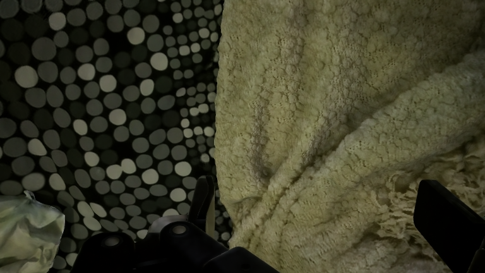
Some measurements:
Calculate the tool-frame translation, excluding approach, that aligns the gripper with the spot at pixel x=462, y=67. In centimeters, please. 19.1 cm right, 2.3 cm up
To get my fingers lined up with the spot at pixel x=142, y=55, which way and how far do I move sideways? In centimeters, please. 15.3 cm left
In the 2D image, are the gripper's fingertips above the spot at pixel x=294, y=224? Yes
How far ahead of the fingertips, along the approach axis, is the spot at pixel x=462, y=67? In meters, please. About 0.218 m
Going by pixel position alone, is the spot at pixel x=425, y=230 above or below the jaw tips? Below
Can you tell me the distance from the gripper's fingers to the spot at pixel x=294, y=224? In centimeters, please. About 29.9 cm
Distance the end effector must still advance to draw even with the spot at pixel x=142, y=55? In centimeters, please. About 31.9 cm
